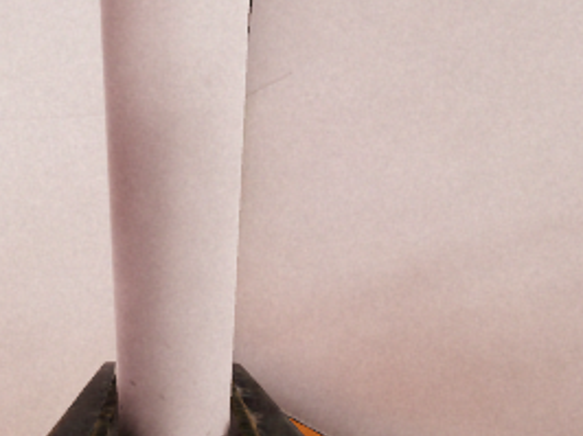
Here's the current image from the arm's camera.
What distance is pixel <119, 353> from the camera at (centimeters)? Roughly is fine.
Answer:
6cm.
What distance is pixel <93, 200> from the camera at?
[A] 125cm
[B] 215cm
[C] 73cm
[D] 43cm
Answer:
[D]
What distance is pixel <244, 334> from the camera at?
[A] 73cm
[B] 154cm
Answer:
[A]
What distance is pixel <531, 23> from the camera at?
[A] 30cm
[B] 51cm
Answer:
[B]
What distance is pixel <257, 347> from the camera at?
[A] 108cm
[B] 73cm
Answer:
[B]
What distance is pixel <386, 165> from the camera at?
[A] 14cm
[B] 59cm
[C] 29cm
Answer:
[B]
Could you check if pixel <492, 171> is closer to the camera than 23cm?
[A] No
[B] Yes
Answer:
[A]
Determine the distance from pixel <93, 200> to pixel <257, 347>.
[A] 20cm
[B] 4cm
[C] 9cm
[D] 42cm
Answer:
[D]
